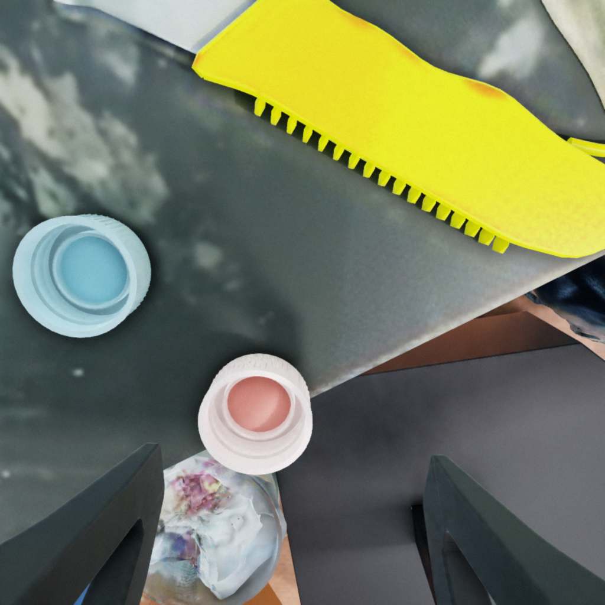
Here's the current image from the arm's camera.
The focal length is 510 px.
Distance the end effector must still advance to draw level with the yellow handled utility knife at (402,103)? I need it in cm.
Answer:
Roughly 5 cm.
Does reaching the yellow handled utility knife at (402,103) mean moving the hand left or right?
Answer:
right
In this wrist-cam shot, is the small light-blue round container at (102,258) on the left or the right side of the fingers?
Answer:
From what I can see, left.
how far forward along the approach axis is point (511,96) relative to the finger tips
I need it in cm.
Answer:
Roughly 6 cm ahead of the tips.
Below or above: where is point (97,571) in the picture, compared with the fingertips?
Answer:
Point (97,571) appears below the fingertips in the picture.
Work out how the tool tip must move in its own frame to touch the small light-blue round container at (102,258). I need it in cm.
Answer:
The gripper should go 5 cm to the left, 3 cm up and 5 cm forward.
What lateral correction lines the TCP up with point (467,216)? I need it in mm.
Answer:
Approximately 44 mm to the right.
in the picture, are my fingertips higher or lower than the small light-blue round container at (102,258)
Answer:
In the picture, the fingertips appear lower than the small light-blue round container at (102,258).
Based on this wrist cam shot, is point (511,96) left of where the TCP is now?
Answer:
No
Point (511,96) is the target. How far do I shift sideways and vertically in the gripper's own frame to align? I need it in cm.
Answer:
Aligning the claw with point (511,96) in the gripper's frame takes 6 cm to the right and 7 cm up.
